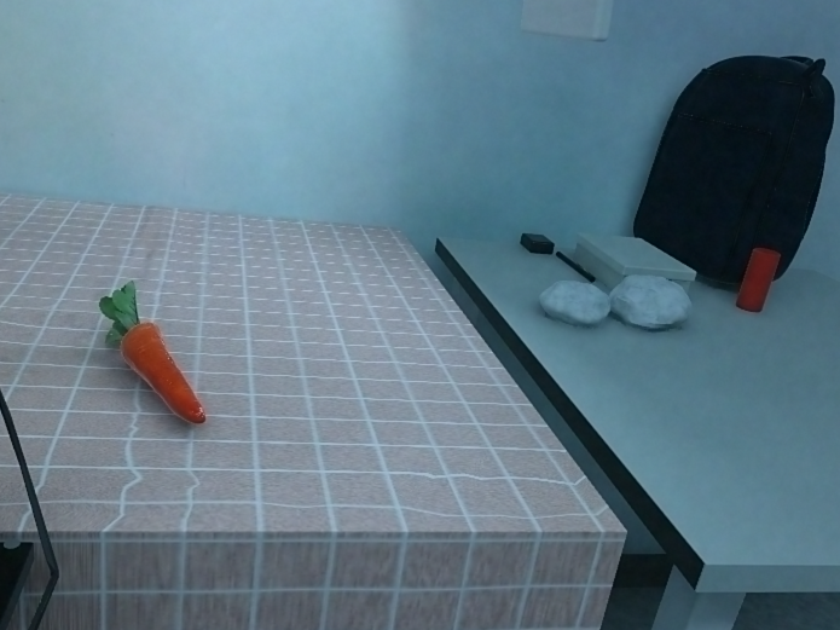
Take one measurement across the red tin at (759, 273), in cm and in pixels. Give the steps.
Physical size ≈ 8.9 cm
Opposite edges: (747, 310), (768, 249)
Size in the image = √((768 − 747)² + (310 − 249)²) = 65 px
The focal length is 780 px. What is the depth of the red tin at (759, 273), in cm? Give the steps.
Depth = focal length × physical size / size in the image = 780 × 8.9 / 65 = 106.8 cm
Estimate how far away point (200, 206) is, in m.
1.204
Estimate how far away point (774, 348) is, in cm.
96.3
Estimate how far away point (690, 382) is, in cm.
82.5
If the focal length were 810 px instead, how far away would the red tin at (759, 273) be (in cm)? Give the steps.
Depth = focal length × physical size / size in the image = 810 × 8.9 / 65 = 110.9 cm
